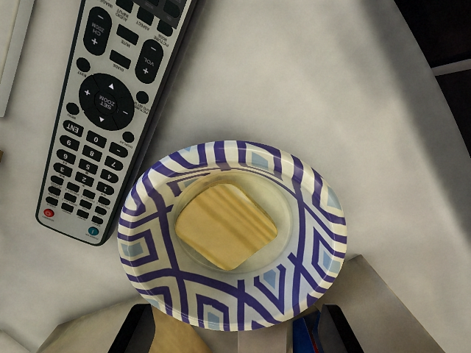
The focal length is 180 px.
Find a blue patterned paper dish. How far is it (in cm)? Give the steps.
Pixel: (309, 204)
Opposite edges: (117, 235), (347, 235)
Apparent size = 347 - 117 = 230 px
Actual size: about 14.3 cm
Depth = focal length * actual size / apparent size = 180 * 14.3 / 230 = 11.2 cm
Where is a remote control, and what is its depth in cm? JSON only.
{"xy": [84, 151], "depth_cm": 11.2}
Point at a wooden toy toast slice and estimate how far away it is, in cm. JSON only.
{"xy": [208, 221], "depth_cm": 14.2}
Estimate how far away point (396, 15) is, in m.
0.107
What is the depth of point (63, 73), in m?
0.118
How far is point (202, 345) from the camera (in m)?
0.201
